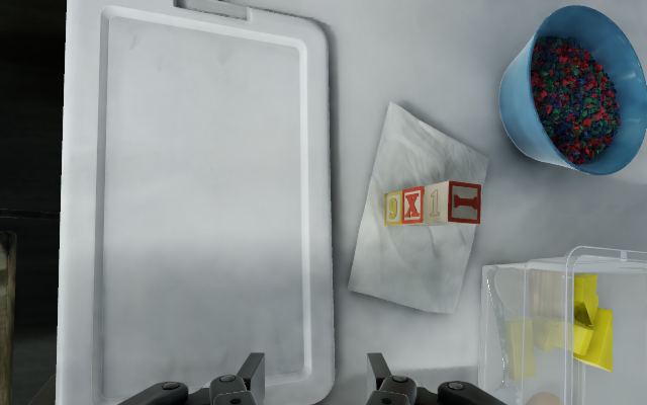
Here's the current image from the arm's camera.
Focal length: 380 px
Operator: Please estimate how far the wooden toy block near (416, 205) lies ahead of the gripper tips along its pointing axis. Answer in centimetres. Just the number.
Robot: 11.8
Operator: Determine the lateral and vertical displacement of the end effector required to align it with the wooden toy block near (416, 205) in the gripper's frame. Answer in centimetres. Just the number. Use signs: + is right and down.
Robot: [7.9, -9.0]
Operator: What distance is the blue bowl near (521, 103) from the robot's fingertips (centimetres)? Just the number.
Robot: 32.6
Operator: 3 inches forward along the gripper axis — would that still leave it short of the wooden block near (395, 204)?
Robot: yes
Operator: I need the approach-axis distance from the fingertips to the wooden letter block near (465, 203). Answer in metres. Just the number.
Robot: 0.085
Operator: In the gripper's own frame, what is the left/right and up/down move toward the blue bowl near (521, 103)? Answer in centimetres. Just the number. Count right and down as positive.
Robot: [19.8, -19.4]
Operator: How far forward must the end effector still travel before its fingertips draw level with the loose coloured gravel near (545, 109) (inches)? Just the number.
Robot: 7.5
